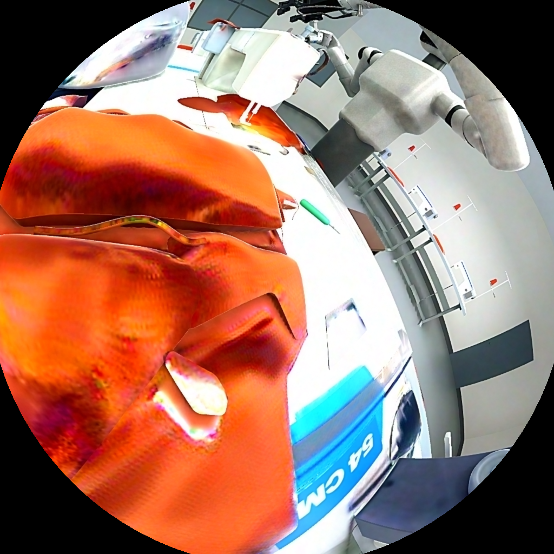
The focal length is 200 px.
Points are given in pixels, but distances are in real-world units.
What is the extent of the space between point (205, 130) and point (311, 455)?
0.453 m

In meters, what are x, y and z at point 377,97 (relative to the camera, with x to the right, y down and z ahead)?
(0.304, -0.543, 0.373)

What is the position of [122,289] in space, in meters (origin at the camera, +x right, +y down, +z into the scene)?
(-0.065, 0.005, 0.067)

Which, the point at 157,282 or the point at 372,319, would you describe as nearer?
the point at 157,282

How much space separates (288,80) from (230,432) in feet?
1.519

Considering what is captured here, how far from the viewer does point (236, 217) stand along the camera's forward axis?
15.0 centimetres

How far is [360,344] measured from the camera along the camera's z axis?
0.231 metres

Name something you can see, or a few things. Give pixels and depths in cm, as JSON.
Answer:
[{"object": "white sewing machine", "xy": [269, 78], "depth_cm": 21.8}, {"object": "orange cloth", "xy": [108, 343], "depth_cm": 5.7}]

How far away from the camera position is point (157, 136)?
95mm

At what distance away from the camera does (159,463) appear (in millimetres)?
61

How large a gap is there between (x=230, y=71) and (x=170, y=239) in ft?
2.023

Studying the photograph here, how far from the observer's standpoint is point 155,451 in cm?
6.3

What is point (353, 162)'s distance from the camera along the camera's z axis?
569 mm

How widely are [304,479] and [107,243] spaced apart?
0.233m

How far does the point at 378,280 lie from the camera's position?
13.22 inches

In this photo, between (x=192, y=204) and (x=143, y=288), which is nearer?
(x=143, y=288)

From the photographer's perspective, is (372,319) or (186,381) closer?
(186,381)

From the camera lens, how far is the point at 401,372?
0.268m
